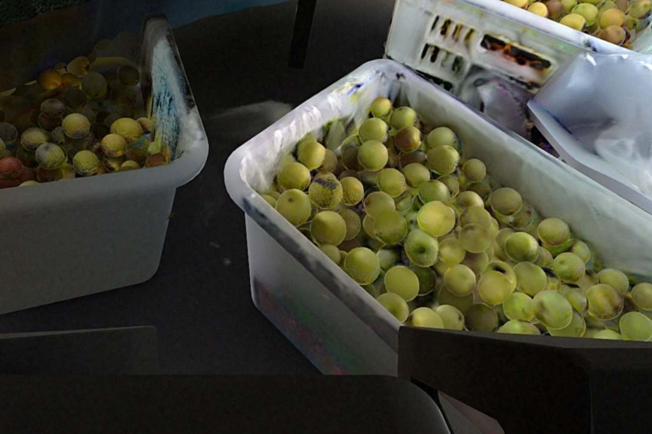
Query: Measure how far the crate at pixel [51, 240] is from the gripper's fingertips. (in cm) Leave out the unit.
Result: 42.6
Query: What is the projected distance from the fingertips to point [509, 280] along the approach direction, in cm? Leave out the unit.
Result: 35.1
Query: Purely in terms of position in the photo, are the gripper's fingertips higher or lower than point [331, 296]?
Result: Lower
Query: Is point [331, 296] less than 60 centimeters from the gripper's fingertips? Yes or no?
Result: Yes
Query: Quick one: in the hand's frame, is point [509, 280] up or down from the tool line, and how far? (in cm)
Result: 9.6 down
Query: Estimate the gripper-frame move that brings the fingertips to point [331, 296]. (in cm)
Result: 2.5 to the right; 9.8 down; 31.3 forward
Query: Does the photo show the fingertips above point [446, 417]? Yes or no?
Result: Yes
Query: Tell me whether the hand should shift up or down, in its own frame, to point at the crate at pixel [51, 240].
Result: down
